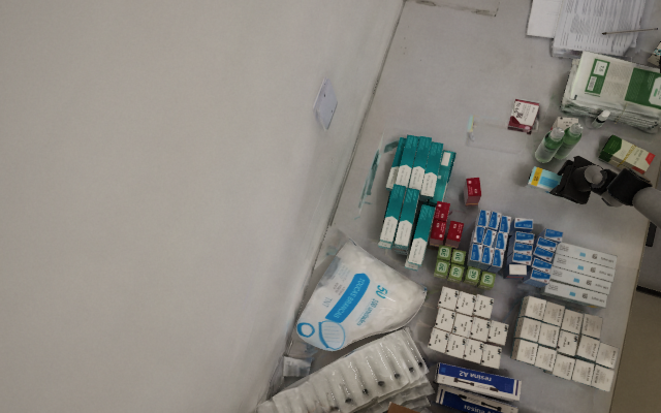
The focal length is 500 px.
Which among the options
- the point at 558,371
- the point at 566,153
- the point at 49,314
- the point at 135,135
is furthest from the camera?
the point at 566,153

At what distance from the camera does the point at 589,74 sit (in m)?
1.33

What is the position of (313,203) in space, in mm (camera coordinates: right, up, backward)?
(-43, 7, -1268)

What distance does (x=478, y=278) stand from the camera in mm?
1262

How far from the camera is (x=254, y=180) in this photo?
0.88 m

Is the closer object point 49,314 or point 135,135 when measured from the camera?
point 49,314

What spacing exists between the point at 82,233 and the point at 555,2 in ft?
4.84

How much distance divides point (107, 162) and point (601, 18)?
1.46 meters

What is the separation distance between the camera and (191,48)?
0.60 meters

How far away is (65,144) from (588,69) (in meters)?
1.31

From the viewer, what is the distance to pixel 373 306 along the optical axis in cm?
125.8

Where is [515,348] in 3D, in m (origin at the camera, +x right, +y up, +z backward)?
(0.451, -0.345, -1.225)

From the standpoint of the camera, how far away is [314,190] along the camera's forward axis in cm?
124.4

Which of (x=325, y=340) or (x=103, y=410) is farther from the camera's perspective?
(x=325, y=340)

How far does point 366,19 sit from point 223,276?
76.0cm

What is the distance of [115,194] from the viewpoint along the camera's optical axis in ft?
1.77

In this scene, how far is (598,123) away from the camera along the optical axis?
1.35 metres

